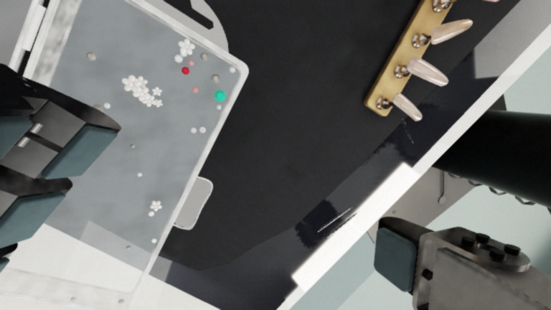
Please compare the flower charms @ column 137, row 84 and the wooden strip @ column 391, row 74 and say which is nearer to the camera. The flower charms
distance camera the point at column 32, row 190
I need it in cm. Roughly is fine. ~8 centimeters
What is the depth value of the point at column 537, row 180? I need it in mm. ~367 millimeters
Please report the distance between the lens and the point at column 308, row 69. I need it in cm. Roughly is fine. ~15 centimeters
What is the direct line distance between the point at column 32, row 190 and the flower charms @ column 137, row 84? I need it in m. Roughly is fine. ~0.07 meters
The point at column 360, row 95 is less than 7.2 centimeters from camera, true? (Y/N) N
